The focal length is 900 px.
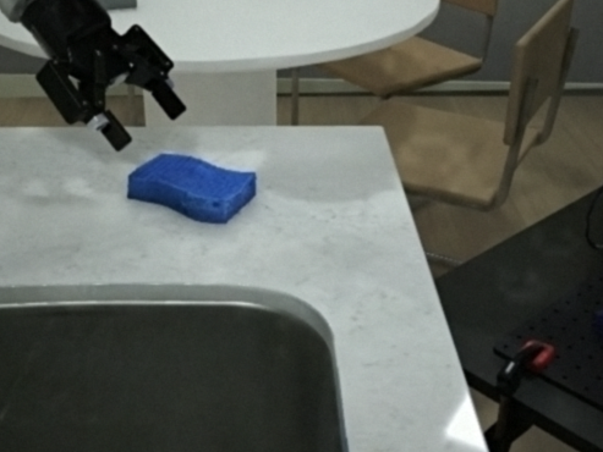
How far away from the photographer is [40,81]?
0.844 m

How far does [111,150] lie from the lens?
1.016m

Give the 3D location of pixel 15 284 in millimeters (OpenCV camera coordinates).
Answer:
(-244, 50, 777)

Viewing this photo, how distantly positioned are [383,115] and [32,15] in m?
1.579

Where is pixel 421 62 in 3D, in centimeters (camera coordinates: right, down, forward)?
(36.7, -50.1, 273.9)

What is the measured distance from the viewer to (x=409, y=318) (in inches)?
29.08

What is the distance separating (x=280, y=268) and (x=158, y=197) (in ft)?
0.559

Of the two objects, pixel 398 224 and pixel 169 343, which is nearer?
pixel 169 343

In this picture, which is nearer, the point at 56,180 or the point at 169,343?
the point at 169,343

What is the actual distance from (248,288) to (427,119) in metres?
1.645

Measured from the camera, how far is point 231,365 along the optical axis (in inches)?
32.18

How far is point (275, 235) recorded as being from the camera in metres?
0.855

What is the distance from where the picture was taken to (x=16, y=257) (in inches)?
32.08

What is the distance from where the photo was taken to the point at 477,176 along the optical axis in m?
2.051

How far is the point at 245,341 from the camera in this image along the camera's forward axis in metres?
0.804

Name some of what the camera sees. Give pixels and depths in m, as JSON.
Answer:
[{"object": "blue sponge", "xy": [174, 188], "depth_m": 0.880}, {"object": "dining chair", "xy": [477, 177], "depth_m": 2.045}]

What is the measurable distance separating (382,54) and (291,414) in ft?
6.988

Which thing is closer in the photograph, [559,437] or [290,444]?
[290,444]
